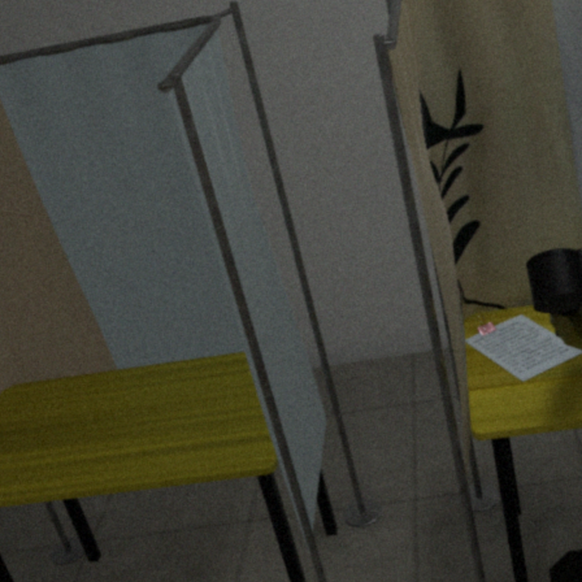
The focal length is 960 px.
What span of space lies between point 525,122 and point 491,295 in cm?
55.2

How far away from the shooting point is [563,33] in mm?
2468

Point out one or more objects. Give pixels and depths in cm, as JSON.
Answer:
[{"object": "booth curtain", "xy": [418, 135], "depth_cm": 218.1}, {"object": "white document", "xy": [539, 347], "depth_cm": 263.8}]

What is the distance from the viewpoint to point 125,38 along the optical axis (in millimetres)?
2599

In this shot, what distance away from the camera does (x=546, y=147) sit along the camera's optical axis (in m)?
2.61

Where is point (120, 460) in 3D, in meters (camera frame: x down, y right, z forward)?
(0.461, -0.462, 2.640)

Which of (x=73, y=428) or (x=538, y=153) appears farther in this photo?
(x=73, y=428)

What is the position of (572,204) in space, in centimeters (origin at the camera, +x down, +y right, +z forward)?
(-24.7, 80.1, 268.9)

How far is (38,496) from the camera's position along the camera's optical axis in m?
2.58

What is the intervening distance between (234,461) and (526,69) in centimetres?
128.6

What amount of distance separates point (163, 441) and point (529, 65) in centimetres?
141.8

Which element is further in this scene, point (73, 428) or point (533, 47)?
point (73, 428)

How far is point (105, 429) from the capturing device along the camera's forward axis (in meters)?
2.80

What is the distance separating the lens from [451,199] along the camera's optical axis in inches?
106.80

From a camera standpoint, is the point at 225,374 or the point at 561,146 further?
the point at 225,374

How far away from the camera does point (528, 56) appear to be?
2.49 meters

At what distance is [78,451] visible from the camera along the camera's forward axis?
8.964 feet

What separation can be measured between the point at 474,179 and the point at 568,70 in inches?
15.55
